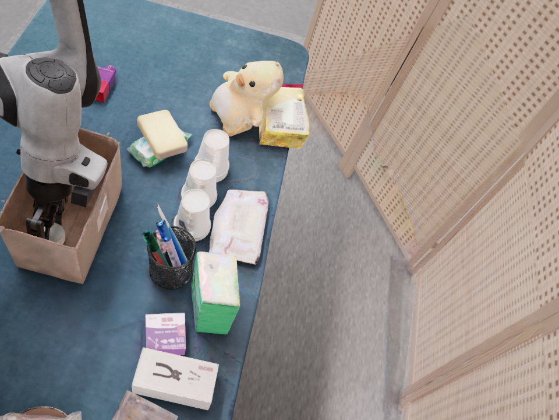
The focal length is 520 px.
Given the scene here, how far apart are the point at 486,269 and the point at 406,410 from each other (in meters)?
0.538

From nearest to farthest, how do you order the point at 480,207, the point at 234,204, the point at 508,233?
the point at 234,204, the point at 508,233, the point at 480,207

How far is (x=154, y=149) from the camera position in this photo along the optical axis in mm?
1067

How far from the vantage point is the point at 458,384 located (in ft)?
4.526

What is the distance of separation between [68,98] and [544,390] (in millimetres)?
1011

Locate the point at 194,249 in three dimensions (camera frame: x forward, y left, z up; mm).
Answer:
(908, 152, -71)

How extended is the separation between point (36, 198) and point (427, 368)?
1.252 meters

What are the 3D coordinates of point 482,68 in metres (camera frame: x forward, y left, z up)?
(1.465, -0.557, 0.390)

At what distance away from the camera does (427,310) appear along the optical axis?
174.8cm

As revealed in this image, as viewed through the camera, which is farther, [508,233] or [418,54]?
[418,54]

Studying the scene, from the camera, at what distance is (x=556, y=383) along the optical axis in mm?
1011

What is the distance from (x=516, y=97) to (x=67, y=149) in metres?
1.153

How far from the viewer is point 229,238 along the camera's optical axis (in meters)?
1.020

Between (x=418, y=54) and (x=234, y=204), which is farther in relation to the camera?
(x=418, y=54)

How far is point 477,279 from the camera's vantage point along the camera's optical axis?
147.3 centimetres

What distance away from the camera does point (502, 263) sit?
136.3 cm

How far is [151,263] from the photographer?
902 millimetres

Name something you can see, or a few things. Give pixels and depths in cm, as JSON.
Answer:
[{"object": "yellow animal toy", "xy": [245, 103], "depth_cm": 113.8}, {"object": "white box", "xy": [169, 371], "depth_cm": 82.9}]
